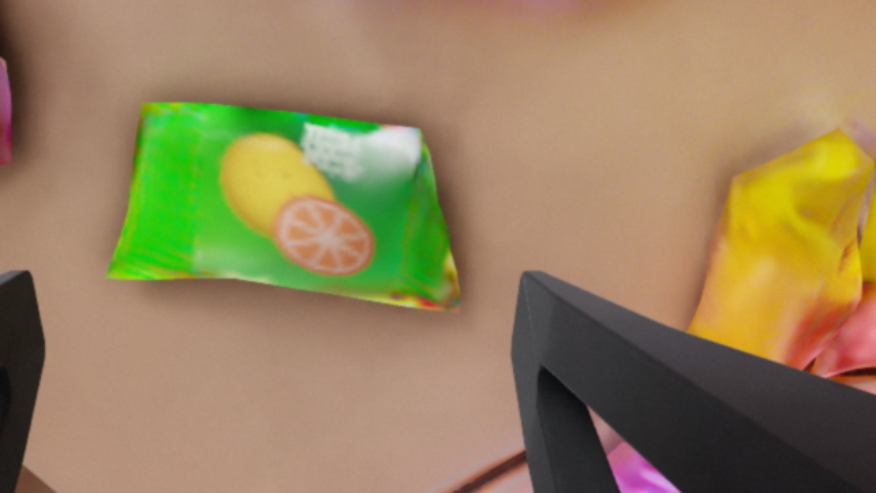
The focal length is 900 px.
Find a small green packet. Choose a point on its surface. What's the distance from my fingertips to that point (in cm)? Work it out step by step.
Where the fingertips would meet: pixel (277, 309), depth ≈ 12.7 cm
Small green packet: pixel (332, 187), depth ≈ 15.8 cm
Forward = object depth − fingertip depth = 15.8 − 12.7 = 3.1 cm
Right of the fingertips ≈ 0.8 cm
Down from the fingertips ≈ -2.0 cm
Total distance = √(forward² + right² + down²) = √(3.1² + 0.8² + (-2.0)²) = 3.8 cm
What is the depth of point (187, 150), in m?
0.16
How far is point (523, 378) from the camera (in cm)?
12.1
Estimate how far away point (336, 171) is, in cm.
15.8
